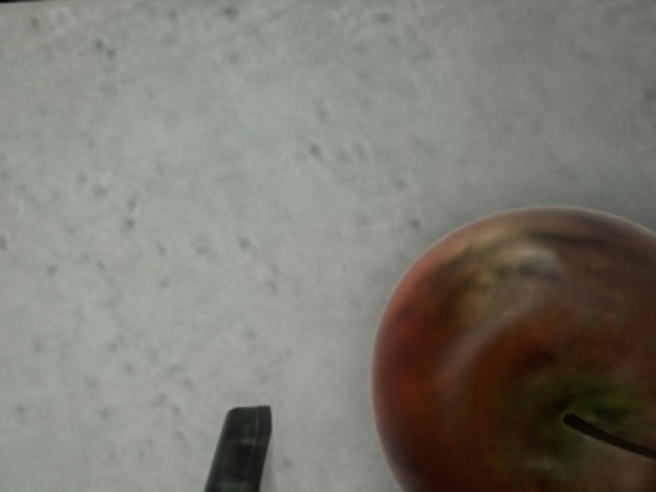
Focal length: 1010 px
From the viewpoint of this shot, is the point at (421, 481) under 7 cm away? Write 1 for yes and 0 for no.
0
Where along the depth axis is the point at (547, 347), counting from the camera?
15.8 cm.
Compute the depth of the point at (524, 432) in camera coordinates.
16.2 cm.
